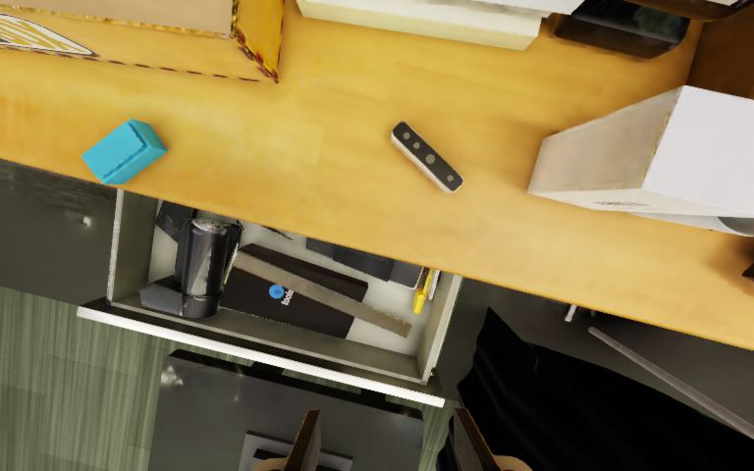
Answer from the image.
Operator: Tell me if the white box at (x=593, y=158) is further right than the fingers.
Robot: yes
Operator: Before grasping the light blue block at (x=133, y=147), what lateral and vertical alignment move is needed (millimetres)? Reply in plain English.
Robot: The offset is 234 millimeters left and 183 millimeters up.
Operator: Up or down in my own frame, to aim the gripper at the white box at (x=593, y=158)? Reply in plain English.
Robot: In the gripper's own frame, the vertical direction toward the white box at (x=593, y=158) is up.
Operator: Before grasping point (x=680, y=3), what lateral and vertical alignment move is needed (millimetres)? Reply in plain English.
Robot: That's 206 millimeters right and 260 millimeters up.
